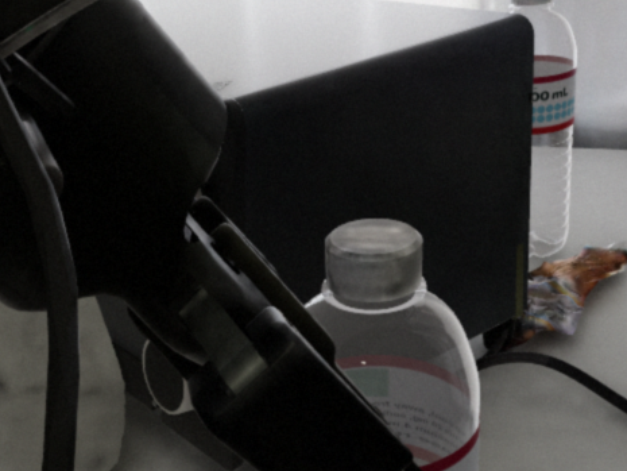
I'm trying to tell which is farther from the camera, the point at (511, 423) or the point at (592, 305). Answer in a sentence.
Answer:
The point at (592, 305) is deeper.
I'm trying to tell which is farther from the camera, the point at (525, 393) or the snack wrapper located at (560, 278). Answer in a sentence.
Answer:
The snack wrapper located at (560, 278) is deeper.
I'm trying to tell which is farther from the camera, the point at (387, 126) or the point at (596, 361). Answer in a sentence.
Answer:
The point at (596, 361) is deeper.
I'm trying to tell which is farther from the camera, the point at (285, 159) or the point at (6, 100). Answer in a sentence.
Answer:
The point at (285, 159) is deeper.
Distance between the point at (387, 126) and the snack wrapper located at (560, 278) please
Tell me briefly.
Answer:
Roughly 24.1 centimetres in a straight line.
